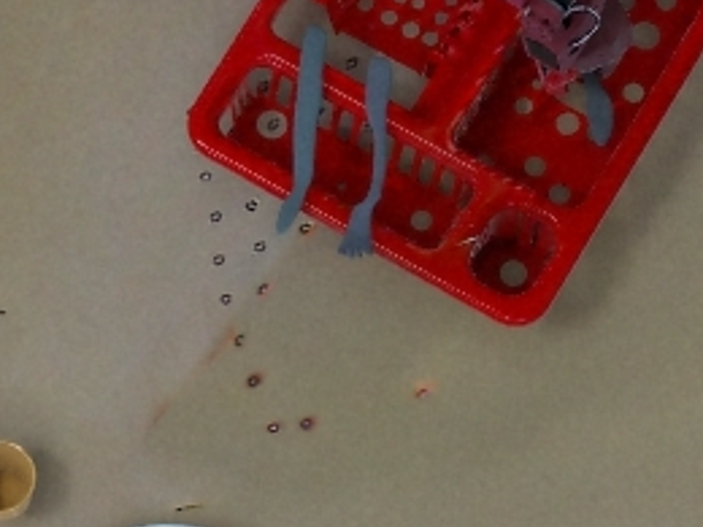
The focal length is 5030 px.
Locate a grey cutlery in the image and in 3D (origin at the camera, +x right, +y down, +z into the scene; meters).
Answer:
(350, 244), at (-0.001, -0.013, 3.325)

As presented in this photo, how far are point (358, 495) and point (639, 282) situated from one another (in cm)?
24.0

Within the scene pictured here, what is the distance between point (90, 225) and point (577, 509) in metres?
0.38

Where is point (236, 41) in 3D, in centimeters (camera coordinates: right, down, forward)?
(-7.7, -14.9, 337.3)

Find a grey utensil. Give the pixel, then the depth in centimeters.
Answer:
(304,122), 335.2 centimeters

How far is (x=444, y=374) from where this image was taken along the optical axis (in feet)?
11.08

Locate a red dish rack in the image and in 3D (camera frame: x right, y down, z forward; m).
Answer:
[461, 274], at (0.072, 0.007, 3.324)

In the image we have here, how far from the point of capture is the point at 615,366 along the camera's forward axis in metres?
3.38

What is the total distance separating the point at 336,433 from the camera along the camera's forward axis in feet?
11.05

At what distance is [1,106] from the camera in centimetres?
343.3

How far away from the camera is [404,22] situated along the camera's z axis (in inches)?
135.41

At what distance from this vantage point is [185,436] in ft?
11.05

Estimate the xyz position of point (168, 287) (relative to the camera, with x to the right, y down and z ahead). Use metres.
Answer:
(-0.123, 0.016, 3.397)

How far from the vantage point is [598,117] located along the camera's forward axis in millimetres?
3415

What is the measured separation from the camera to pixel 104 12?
345.0cm
